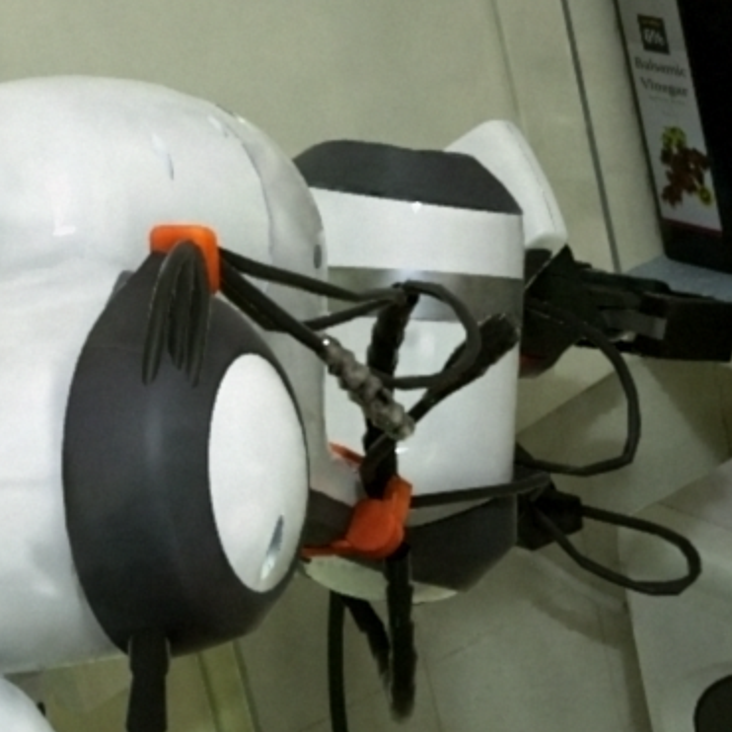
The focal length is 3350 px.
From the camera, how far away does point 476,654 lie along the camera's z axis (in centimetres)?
186.8

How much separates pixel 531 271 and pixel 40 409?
20.76 inches

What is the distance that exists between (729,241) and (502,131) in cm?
39.1

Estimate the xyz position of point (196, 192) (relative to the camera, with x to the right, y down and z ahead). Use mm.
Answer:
(-54, -55, 1061)

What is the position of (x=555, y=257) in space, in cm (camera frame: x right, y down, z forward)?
(8.5, -4.9, 150.3)

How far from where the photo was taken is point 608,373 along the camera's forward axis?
1.798 meters

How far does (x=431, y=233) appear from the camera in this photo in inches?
51.96

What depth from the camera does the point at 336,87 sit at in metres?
1.631

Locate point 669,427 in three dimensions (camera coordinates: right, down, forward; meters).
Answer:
(0.172, 0.034, 1.906)

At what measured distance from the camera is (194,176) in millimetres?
1063

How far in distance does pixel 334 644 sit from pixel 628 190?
0.307m

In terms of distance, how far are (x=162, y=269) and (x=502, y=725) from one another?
3.173 ft

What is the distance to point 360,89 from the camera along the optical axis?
5.389 ft

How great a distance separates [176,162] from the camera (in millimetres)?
1057

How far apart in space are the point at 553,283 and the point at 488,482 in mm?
185

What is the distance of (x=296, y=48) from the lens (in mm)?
1609

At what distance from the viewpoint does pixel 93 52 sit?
1.524 meters
